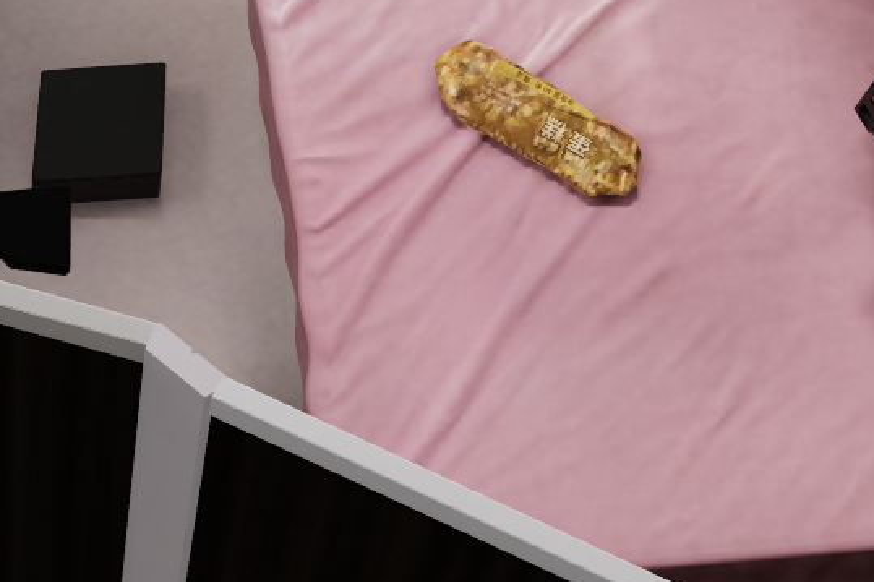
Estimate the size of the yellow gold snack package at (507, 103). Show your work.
Actual size ≈ 20.9 cm
Edge pixels: (436, 60), (637, 183)
Size in the image = sqrt((637 - 436)^2 + (183 - 60)^2) = 236 px
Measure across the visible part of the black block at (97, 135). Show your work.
Actual size ≈ 14.1 cm
Edge pixels: (95, 200), (101, 66)
Size in the image = sqrt((101 - 95)^2 + (200 - 66)^2) = 134 px
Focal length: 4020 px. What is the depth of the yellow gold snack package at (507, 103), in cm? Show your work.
Distance from the camera = focal length * actual size / size in the image = 4020 * 20.9 / 236 = 356.0 cm
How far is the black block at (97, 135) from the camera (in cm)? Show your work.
Distance from the camera = focal length * actual size / size in the image = 4020 * 14.1 / 134 = 423.0 cm
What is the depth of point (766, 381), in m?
3.50
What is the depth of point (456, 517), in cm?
235.6
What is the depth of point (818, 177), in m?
3.58
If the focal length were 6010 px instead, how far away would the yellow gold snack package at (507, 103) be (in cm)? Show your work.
Distance from the camera = focal length * actual size / size in the image = 6010 * 20.9 / 236 = 532.2 cm
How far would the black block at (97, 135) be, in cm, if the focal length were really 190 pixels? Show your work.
Distance from the camera = focal length * actual size / size in the image = 190 * 14.1 / 134 = 20.0 cm
